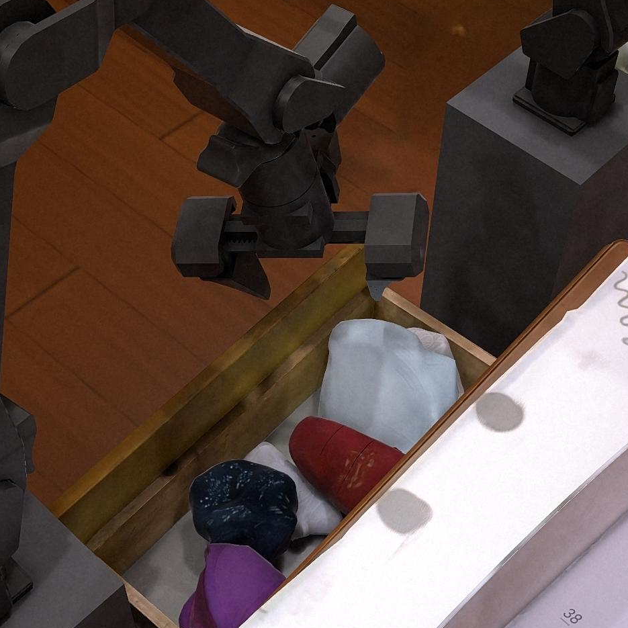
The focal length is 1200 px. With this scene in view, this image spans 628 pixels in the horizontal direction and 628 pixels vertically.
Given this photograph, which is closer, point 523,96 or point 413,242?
point 413,242

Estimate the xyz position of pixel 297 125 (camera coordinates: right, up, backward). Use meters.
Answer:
(-0.010, 0.116, -0.738)

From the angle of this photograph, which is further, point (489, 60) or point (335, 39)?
point (489, 60)

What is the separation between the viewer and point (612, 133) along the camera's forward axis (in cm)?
99.7

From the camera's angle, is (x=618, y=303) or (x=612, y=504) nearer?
(x=612, y=504)

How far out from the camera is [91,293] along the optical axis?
150.9 centimetres

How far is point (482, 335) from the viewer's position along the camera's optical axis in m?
1.185

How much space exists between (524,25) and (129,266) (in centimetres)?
74.7

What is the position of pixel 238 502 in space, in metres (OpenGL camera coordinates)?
(-0.059, -0.149, -0.944)

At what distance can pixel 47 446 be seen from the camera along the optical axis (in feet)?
4.492

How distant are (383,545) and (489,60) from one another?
1.184m

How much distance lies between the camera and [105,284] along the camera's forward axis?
1518 mm

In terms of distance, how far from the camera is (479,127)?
1.007m

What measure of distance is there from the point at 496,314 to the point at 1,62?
0.733 m

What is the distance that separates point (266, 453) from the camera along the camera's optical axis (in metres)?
1.012

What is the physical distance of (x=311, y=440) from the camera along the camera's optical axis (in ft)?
3.181

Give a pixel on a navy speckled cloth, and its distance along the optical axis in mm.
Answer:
[234,486], 963 mm

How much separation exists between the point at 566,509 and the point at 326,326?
1.437 feet
